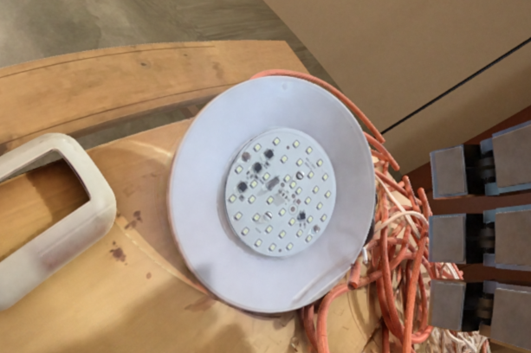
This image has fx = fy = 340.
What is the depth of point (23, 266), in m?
0.132
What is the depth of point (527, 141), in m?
0.113
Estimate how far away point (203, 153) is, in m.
0.192
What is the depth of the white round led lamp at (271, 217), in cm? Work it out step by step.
Actual size ≈ 15.2 cm
Opposite edges: (271, 76), (271, 312)
Size in pixels = 312 - 76 = 236 px
Depth = focal length * actual size / size in pixels = 340 * 15.2 / 236 = 21.9 cm
